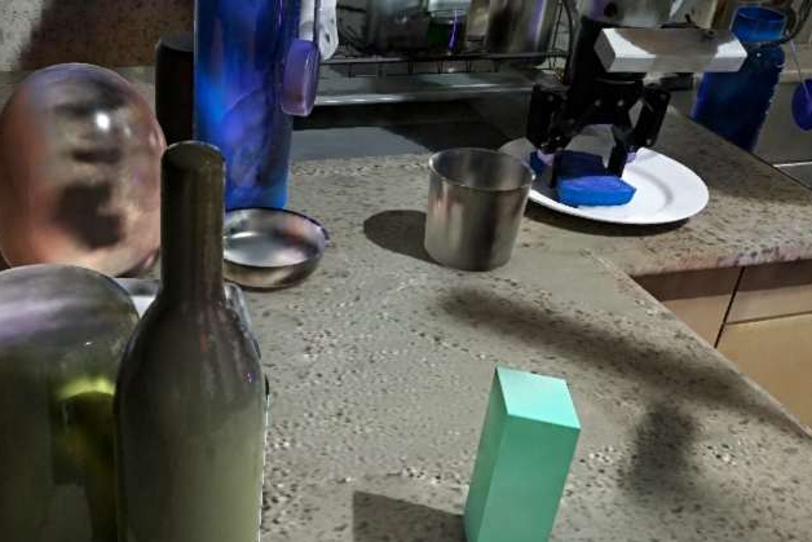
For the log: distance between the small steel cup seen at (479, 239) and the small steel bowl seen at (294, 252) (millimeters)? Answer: 164
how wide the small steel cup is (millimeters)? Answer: 84
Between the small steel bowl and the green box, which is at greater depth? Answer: small steel bowl
